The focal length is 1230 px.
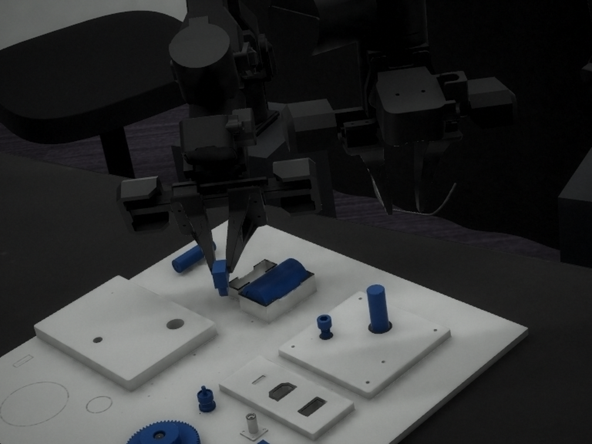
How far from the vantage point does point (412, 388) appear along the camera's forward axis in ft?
3.417

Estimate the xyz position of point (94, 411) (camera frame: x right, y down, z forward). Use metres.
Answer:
(-0.176, 0.165, 1.077)

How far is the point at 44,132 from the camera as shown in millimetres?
2347

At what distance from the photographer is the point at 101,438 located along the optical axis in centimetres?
104.3

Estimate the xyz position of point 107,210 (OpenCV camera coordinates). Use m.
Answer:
(-0.216, -0.014, 1.412)

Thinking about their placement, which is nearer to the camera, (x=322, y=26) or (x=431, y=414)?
(x=322, y=26)

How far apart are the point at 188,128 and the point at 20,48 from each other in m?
1.678

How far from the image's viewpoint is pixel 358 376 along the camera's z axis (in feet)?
3.452

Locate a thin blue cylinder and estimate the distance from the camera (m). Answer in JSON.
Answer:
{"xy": [186, 259], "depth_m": 1.252}

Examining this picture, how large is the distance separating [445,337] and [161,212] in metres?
0.300

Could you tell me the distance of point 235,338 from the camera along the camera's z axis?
1.142 meters

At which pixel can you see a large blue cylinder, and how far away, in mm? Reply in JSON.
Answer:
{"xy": [286, 278], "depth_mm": 1165}

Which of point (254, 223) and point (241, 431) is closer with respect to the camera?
point (241, 431)

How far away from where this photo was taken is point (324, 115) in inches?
38.51

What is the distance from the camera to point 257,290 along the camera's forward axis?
1148mm

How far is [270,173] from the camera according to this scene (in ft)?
4.882

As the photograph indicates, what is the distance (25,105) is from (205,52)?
1348 mm

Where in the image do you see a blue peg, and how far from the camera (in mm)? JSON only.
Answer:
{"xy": [373, 293], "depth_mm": 1085}

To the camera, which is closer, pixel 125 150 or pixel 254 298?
pixel 254 298

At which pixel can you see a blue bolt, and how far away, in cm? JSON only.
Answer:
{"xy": [324, 321], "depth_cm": 109.7}

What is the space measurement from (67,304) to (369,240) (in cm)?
31.6
